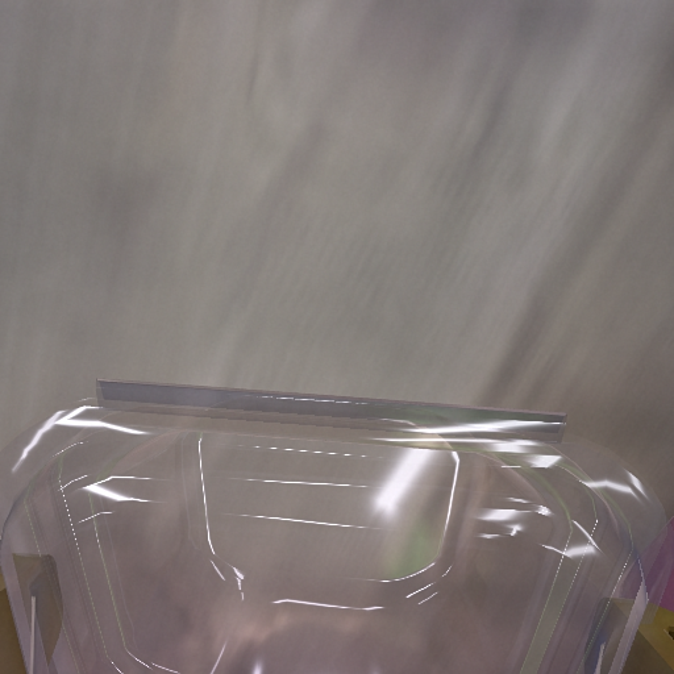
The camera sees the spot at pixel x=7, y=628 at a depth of 83 mm.
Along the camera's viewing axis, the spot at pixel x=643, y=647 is 80 mm out.
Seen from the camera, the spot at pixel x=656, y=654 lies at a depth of 77 mm.
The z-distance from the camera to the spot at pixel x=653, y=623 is 83 mm.
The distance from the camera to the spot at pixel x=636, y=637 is 82 mm.
